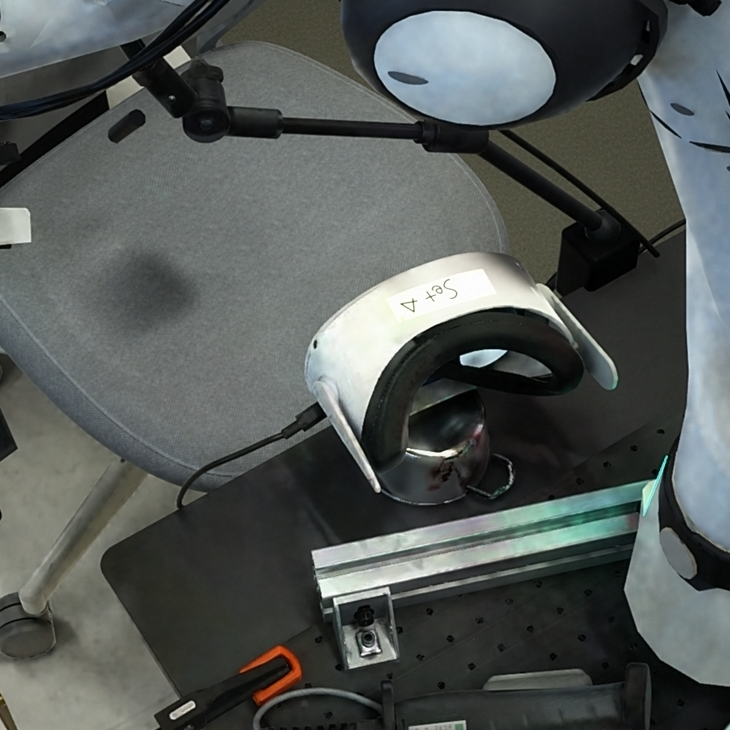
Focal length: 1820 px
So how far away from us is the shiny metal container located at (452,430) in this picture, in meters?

1.30 m.

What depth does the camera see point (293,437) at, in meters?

1.65 m.

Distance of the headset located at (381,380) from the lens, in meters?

1.21 m.

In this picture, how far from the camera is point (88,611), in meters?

2.06 m.

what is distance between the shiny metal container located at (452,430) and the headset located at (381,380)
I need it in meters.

0.11 m.

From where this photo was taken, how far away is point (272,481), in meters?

1.34 m.

